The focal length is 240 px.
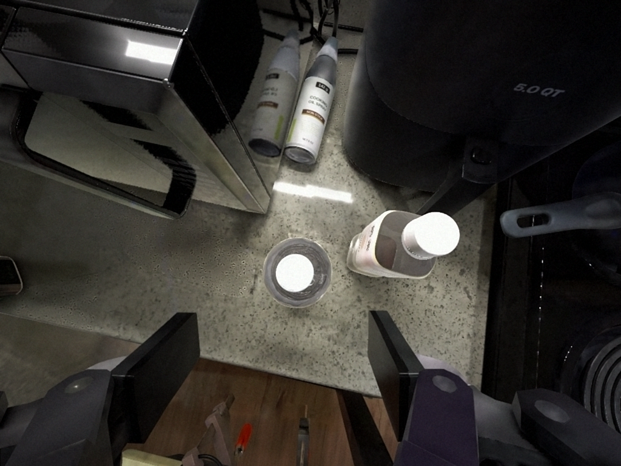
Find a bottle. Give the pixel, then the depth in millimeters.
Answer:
(388, 255), 208 millimeters

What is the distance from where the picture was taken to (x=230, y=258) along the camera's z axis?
0.380 metres

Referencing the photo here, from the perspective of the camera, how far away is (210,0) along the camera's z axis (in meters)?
0.131

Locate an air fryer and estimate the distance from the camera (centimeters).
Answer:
(470,166), 23.6 centimeters

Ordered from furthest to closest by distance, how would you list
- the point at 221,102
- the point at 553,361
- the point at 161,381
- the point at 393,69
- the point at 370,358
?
the point at 553,361 → the point at 393,69 → the point at 221,102 → the point at 370,358 → the point at 161,381

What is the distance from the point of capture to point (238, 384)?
114.1cm

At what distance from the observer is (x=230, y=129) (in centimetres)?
18.9

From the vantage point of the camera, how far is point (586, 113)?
19.6 cm

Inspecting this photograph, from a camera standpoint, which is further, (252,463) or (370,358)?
(252,463)

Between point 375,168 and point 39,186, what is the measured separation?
1.775 feet

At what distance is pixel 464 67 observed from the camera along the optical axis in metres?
0.179

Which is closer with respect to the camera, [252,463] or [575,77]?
[575,77]

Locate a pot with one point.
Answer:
[603,204]

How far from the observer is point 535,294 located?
30.8 centimetres

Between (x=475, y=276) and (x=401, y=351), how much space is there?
379 mm

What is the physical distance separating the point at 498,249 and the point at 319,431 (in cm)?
117.5

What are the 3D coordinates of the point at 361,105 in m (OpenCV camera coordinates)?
(0.061, -0.152, 0.291)

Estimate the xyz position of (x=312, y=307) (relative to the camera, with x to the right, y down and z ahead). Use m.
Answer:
(0.003, 0.112, 0.368)

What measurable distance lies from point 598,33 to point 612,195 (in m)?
0.195

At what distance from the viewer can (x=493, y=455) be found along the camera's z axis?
0.050 metres

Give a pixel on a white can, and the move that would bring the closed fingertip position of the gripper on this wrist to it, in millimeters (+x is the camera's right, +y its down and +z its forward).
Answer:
(319, 96), offset (25, -247, 258)
